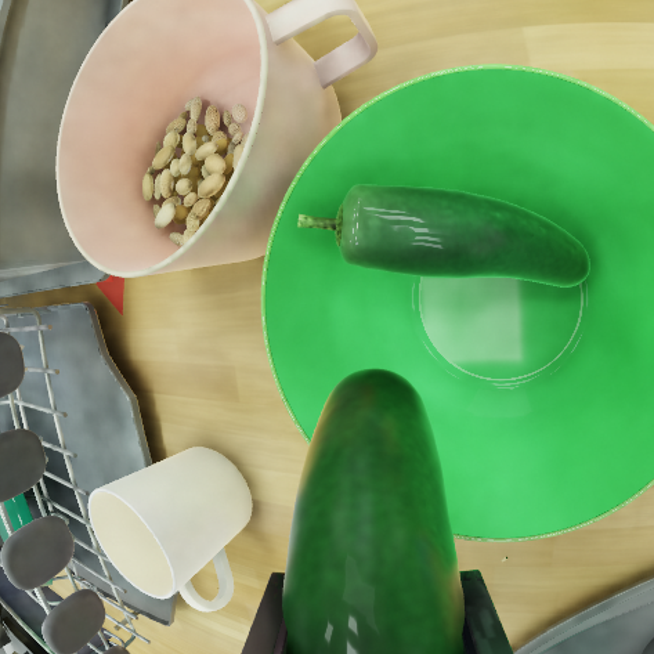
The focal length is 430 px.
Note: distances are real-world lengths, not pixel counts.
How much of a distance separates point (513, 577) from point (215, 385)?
208 mm

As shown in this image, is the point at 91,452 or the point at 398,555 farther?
the point at 91,452

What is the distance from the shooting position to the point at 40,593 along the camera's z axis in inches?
8.31

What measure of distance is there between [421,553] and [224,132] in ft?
0.762

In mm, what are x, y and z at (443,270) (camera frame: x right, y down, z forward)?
(39, -19, 140)

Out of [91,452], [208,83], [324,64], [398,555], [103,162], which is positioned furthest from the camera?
[91,452]

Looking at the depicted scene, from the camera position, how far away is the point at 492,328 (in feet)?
0.585

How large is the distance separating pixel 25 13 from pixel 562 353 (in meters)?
0.380

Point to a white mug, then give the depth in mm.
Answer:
(209, 502), 221 mm

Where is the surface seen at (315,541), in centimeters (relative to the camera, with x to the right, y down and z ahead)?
(-0.3, 3.9, 7.1)

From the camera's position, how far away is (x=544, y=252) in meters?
0.137

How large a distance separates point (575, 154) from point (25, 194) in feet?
0.963

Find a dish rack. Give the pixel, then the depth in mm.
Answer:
(49,411), 263 mm

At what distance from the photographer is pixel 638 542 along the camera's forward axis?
0.524ft

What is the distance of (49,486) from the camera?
35.7cm

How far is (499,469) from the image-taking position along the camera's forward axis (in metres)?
0.152

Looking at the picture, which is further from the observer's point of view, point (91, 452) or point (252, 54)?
point (91, 452)

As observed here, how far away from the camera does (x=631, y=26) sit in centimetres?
12.6

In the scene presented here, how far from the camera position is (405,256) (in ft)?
0.444

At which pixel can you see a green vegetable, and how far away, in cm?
[369, 437], 8.5 cm
